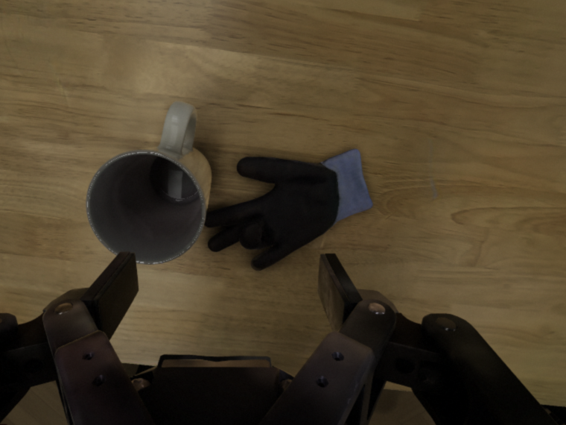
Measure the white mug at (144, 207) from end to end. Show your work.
Physical size ≈ 12.0 cm
Edges: (102, 245), (203, 155)
Apparent size = √((203 − 102)² + (245 − 155)²) = 135 px
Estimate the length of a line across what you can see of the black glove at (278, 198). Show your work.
Physical size ≈ 19.1 cm
Edges: (209, 239), (359, 152)
Apparent size = √((359 − 209)² + (239 − 152)²) = 173 px
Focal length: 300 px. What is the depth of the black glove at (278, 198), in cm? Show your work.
Depth = focal length × physical size ÷ apparent size = 300 × 19.1 ÷ 173 = 33.1 cm
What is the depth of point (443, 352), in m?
0.083
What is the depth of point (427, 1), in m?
0.296
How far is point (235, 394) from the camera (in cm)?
7.0
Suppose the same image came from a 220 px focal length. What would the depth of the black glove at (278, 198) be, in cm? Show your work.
Depth = focal length × physical size ÷ apparent size = 220 × 19.1 ÷ 173 = 24.3 cm
